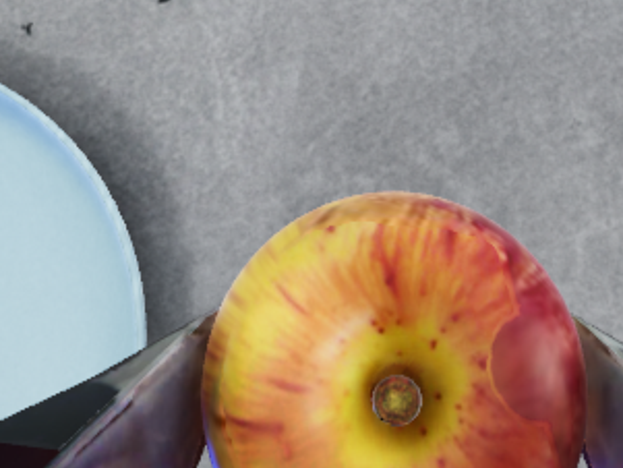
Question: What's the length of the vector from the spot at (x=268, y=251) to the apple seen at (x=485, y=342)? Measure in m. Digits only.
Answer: 0.040

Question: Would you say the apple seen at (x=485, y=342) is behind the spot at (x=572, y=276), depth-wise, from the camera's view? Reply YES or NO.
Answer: NO

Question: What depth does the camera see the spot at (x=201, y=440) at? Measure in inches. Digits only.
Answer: 4.9

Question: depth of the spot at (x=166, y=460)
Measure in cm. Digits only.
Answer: 10.9

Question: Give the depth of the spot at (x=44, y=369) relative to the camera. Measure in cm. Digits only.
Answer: 24.4

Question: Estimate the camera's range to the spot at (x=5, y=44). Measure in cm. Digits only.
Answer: 26.1

